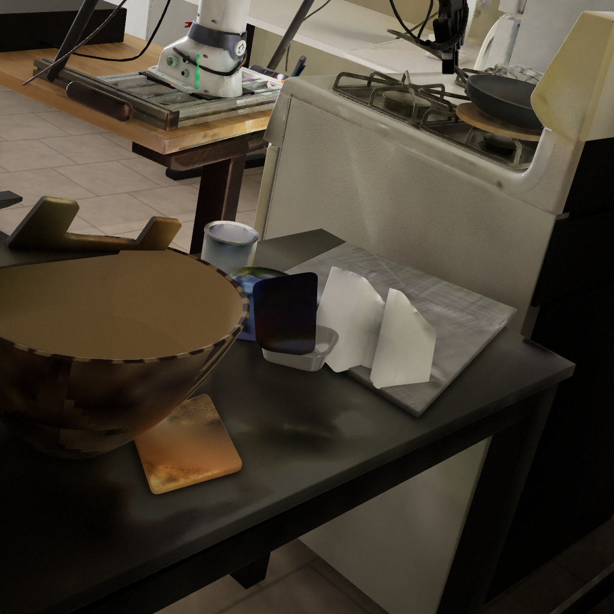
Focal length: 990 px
**What's the as-the-crow-flies distance from the flat rounded square at (168,450) to the burner grate at (384,86)?**
Around 1.18 metres, point to point.

**Which is at less depth: the dark grey frying pan at (481,88) or the black rounded slab at (295,311)?**
The black rounded slab, it seems.

**Depth estimate for the surface at (9,366), please.**
Its depth is about 0.85 metres.

**What's the z-distance of the burner grate at (384,86) from the camera?**
1.99 metres.

**Pick the farther one: the flat rounded square at (168,450) or the white angular sheet at (399,345).**
It would be the white angular sheet.

**Which object lies further away from the lens, the surface at (545,453) or the surface at (275,435)?**
That would be the surface at (545,453).

**camera to the surface at (300,281) distance pls**
1.38 metres, roughly.

**Depth to the surface at (27,291), please.**
About 1.05 metres from the camera.

